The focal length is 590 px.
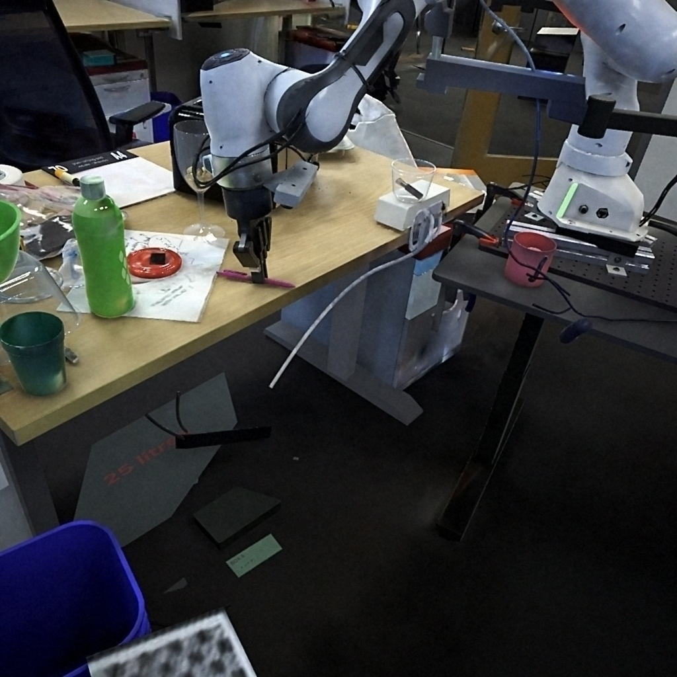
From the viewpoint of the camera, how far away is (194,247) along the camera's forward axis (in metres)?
1.10

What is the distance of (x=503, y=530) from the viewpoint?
1551 mm

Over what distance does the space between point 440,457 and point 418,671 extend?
626mm

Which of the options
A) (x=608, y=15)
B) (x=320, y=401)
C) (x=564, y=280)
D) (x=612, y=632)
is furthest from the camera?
(x=320, y=401)

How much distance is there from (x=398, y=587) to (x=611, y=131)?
1085mm

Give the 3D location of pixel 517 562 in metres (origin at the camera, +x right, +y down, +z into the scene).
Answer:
(0.450, 0.564, 1.476)

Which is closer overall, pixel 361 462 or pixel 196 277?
pixel 196 277

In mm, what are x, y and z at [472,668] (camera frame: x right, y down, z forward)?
(287, 706, 1258)

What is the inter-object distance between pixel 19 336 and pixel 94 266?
14.9 cm

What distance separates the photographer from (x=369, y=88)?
2.679 ft

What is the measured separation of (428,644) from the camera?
129.0cm

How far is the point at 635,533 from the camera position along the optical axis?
1.58 m

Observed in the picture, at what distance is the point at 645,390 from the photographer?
6.856 feet

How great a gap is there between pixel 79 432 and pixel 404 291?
1.02 meters

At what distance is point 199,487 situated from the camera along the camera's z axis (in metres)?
1.57

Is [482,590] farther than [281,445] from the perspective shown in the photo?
No

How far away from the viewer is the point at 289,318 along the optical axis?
216.8 centimetres
